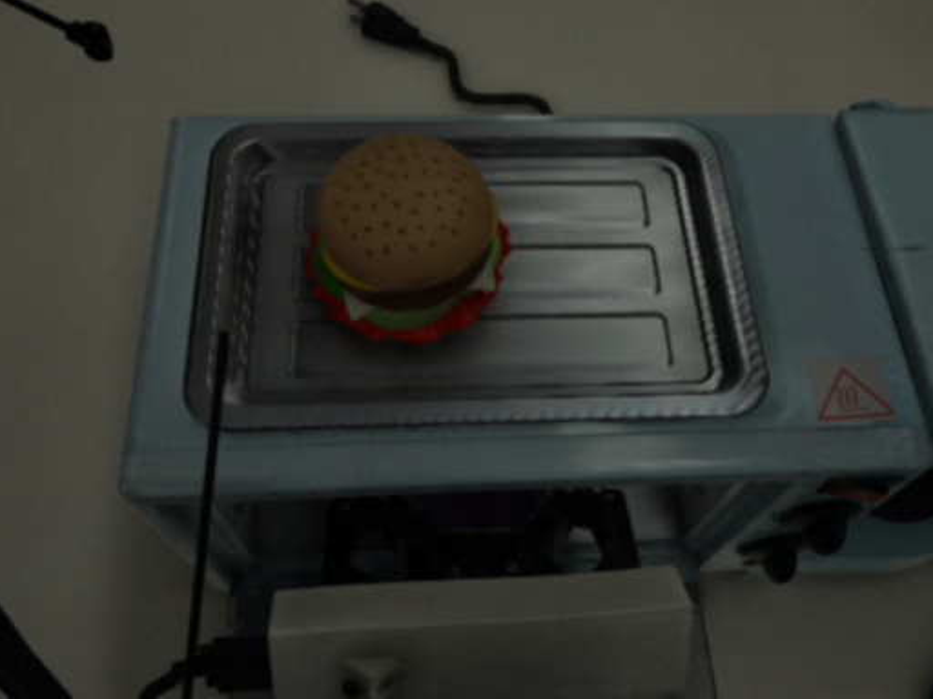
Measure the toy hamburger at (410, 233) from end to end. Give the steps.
True size ≈ 8.1 cm
Edges: (377, 342), (440, 140)
Size in pixels = sqrt((440 - 377)^2 + (342 - 140)^2) = 212 px
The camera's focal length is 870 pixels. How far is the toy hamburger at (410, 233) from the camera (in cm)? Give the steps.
Depth = focal length * true size / size in pixels = 870 * 8.1 / 212 = 33.2 cm
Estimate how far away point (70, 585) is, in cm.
49.7
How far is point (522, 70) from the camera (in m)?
0.70
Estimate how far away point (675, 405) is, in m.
0.34
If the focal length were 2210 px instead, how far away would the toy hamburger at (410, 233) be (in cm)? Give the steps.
Depth = focal length * true size / size in pixels = 2210 * 8.1 / 212 = 84.4 cm
